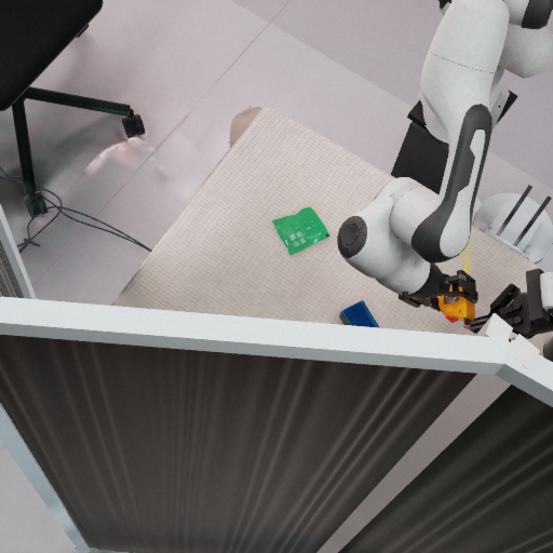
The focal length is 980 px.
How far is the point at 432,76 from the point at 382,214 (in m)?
0.235

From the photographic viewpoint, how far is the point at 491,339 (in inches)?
34.36

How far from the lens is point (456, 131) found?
1.520 metres

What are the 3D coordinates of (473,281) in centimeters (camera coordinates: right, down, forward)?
(35.7, 0.9, 176.9)

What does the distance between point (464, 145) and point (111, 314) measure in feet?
2.718

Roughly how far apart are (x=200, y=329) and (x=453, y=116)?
0.806 metres

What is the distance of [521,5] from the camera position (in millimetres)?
1540

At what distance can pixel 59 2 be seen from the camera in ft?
8.324

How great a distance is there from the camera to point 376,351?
0.859 metres

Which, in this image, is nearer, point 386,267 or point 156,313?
point 156,313

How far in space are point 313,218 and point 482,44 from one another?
0.674 meters

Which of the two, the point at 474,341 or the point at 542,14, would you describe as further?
the point at 542,14

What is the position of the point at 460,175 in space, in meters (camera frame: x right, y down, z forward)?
(0.288, -0.158, 1.527)

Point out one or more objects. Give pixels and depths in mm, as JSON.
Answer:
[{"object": "green packet", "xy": [304, 230], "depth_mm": 2068}]

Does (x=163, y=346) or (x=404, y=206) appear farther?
(x=404, y=206)

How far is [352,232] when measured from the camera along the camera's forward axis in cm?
160.7

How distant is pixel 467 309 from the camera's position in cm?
179.5

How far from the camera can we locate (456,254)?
62.00 inches
